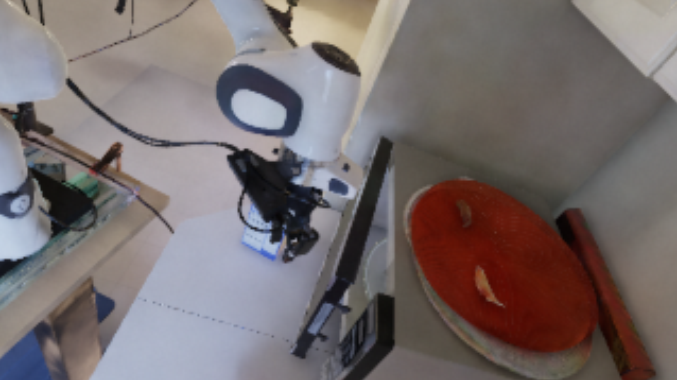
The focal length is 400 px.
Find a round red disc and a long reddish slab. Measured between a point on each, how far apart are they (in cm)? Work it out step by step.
Round red disc: at (512, 272), depth: about 75.1 cm
Long reddish slab: at (637, 366), depth: about 68.5 cm
Offset in the image plane: about 24.2 cm
Depth offset = 75.1 - 68.5 = 6.6 cm
Total distance = sqrt(offset in the image plane^2 + depth offset^2) = sqrt(24.2^2 + 6.6^2) = 25.1 cm
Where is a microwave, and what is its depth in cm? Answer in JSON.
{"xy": [385, 361], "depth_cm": 59.8}
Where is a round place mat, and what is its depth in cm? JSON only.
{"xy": [512, 361], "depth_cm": 61.3}
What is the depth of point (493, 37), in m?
0.806
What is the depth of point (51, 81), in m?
0.532
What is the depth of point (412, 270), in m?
0.678
